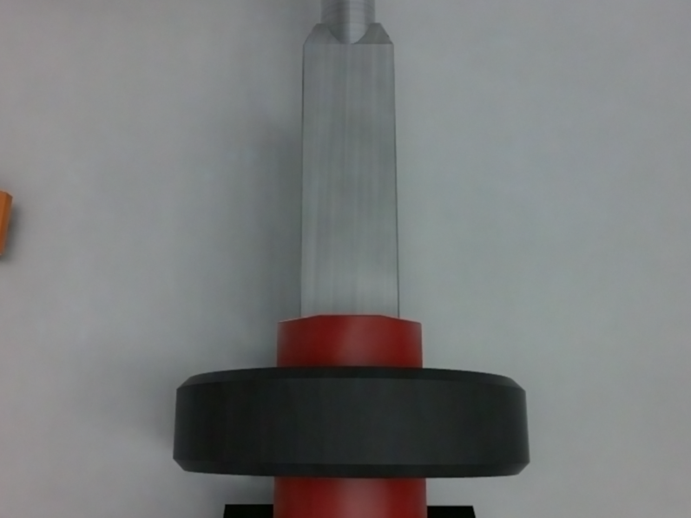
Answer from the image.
(1) Estimate the distance that separates pixel 369,295 and pixel 368,129. I need it in cm. Leave out the unit.
Solution: 2.5
(2) Estimate the distance that separates pixel 182,391 and pixel 272,462. I need it in cm. Leave out the unit.
Solution: 1.9
(3) Estimate the distance that separates pixel 675,412 and pixel 369,83. I need it in cm. Leave out the unit.
Solution: 9.3
(4) quick check: pixel 272,462 or pixel 511,349 closer to cam?
Solution: pixel 272,462
